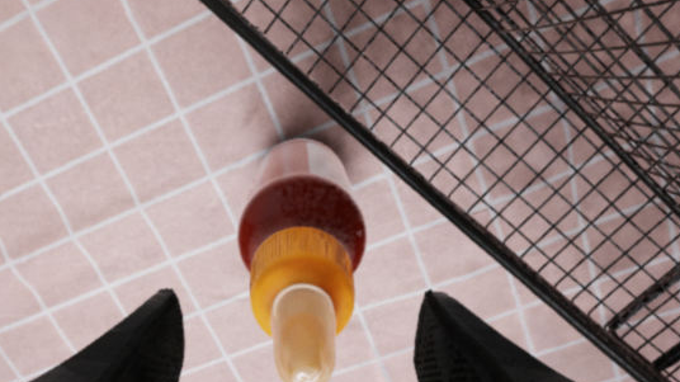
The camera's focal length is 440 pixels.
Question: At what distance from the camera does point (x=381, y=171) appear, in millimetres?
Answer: 259 mm

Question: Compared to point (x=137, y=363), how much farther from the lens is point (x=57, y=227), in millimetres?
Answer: 168 mm

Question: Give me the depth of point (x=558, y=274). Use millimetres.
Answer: 289 mm

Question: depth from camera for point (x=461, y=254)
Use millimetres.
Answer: 275 mm

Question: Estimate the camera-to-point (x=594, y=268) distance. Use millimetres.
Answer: 290 mm

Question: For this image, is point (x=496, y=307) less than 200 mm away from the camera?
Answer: no

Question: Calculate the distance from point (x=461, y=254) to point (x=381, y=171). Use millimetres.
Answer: 71 mm

